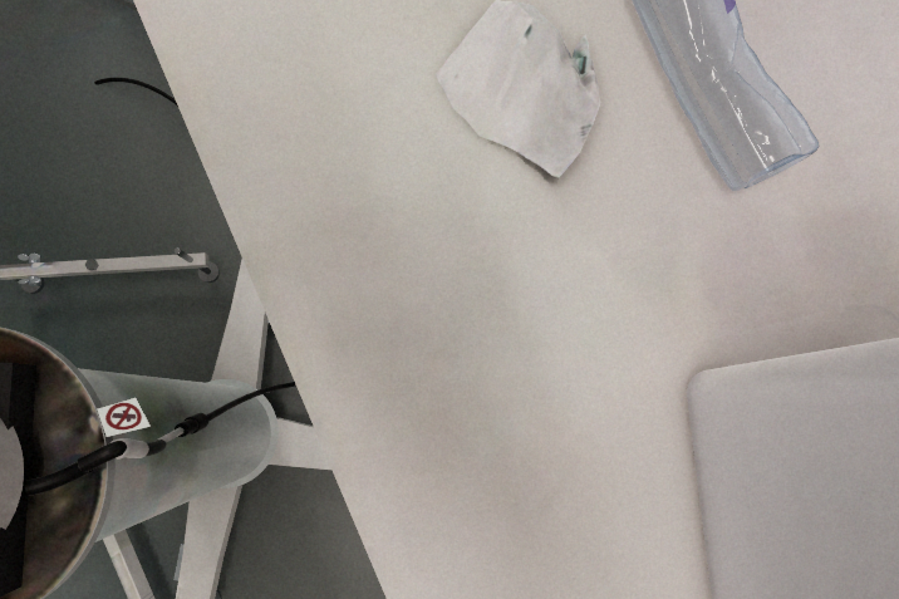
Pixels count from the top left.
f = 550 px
As far as I can tell, the crumpled white wrapper is 0.407m from the camera.
The true width of the crumpled white wrapper is 0.122m.
Of the clear plastic bottle and the levelling bar, the one with the larger depth is the levelling bar.
A string stretched from the crumpled white wrapper located at x=529, y=67 to the levelling bar located at x=30, y=274 would measure 1.068m.
